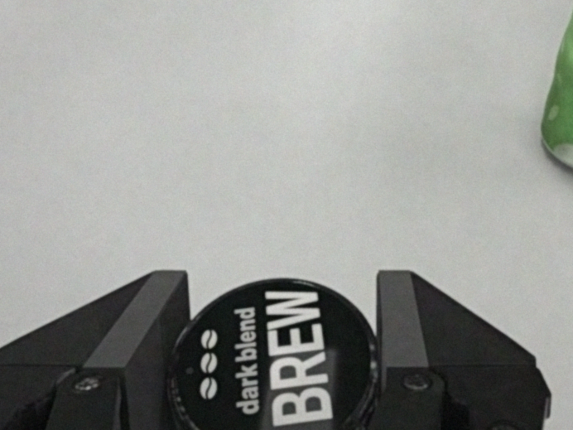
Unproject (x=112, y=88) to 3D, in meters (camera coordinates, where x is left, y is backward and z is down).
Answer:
(0.107, -0.429, -0.078)

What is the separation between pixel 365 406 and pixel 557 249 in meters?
0.235

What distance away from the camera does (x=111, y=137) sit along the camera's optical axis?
398 mm

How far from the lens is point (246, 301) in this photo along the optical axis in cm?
12.9

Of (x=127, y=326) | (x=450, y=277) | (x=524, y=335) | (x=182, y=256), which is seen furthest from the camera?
(x=182, y=256)

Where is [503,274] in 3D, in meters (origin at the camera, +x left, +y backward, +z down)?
(-0.101, -0.311, 0.028)

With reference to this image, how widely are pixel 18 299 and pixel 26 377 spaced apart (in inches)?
9.53

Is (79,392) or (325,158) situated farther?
(325,158)

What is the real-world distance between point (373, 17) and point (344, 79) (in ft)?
0.240

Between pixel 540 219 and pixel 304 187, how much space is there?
12.2 cm

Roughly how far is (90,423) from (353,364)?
0.046 meters

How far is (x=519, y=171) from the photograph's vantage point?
1.160 ft

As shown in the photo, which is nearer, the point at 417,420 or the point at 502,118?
the point at 417,420

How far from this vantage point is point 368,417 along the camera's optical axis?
0.382ft

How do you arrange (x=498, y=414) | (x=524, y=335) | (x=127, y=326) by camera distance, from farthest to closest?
(x=524, y=335), (x=127, y=326), (x=498, y=414)

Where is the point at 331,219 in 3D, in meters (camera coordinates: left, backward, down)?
(-0.023, -0.342, 0.002)

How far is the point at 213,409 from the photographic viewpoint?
0.379 feet

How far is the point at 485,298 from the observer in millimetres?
303

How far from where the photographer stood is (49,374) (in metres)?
0.101

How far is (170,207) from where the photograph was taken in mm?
357

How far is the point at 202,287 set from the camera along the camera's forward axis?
321mm

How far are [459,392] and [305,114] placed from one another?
0.319 metres

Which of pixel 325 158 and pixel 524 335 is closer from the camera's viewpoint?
pixel 524 335
